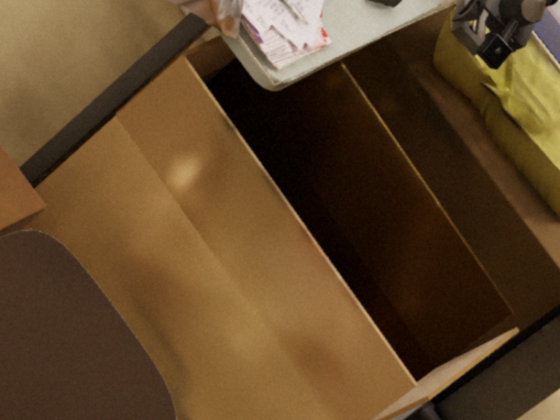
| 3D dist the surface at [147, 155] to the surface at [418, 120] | 0.87 m |
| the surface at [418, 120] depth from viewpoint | 5.11 m |
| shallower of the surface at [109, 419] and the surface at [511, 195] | the surface at [109, 419] |
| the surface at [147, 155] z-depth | 4.38 m |
